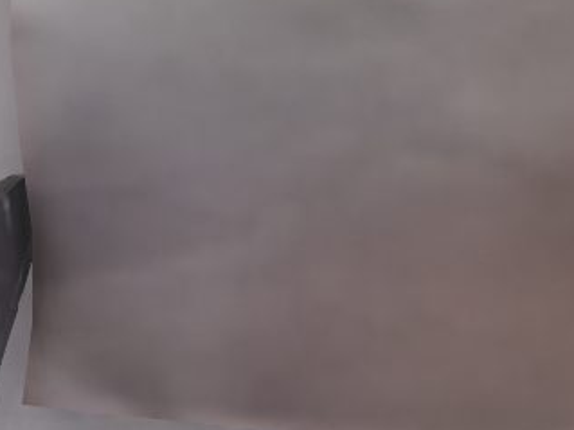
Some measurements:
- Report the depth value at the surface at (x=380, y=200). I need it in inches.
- 4.8 in
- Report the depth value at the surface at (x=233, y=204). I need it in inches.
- 4.8 in
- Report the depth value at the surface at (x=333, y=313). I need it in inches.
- 4.8 in
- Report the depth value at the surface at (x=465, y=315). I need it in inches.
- 4.8 in
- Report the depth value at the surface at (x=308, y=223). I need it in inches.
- 4.8 in
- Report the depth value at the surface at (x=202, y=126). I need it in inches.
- 4.8 in
